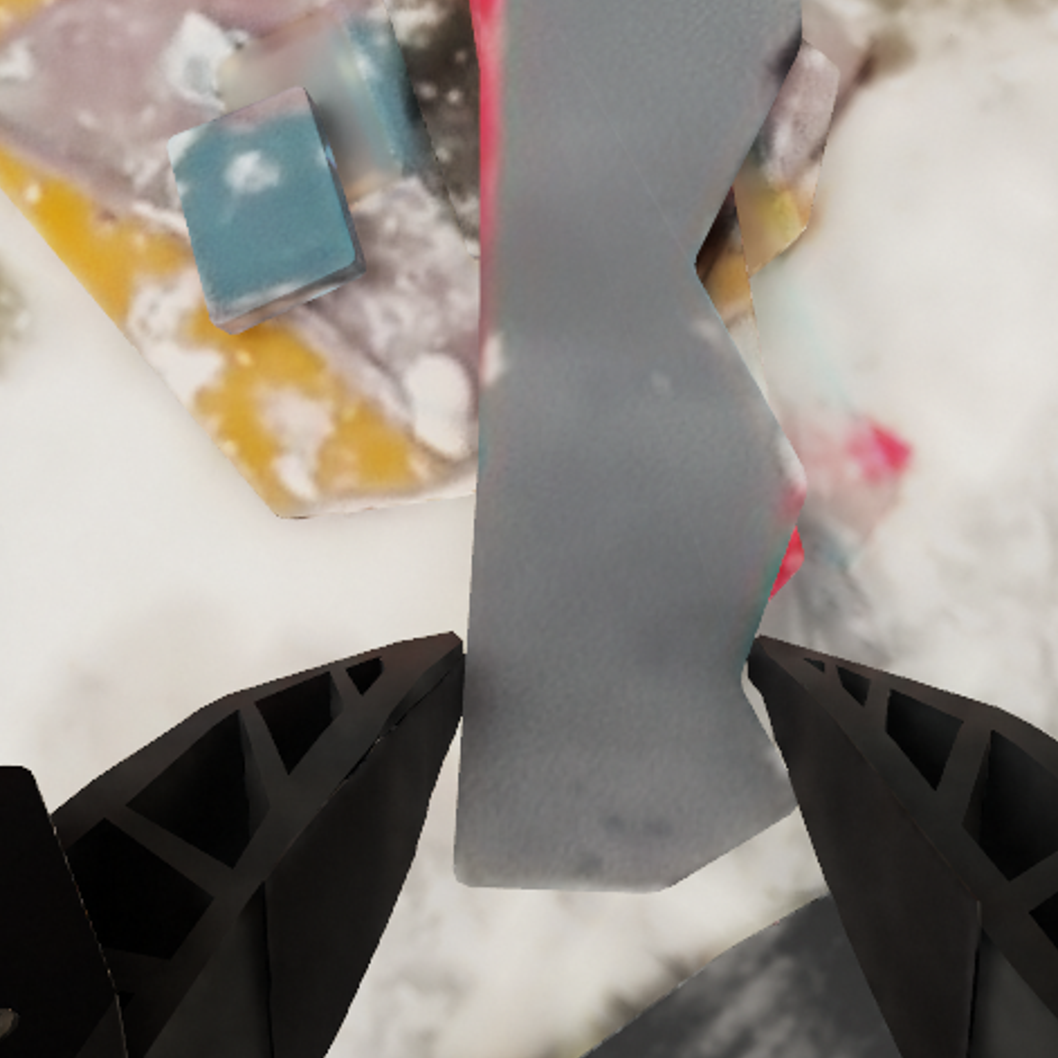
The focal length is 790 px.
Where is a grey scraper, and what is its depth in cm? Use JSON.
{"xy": [672, 546], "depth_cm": 11.8}
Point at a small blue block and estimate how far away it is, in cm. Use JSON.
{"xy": [257, 180], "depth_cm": 15.6}
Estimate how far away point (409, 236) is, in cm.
16.1
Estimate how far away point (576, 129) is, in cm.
11.8
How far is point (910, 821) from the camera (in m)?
0.07
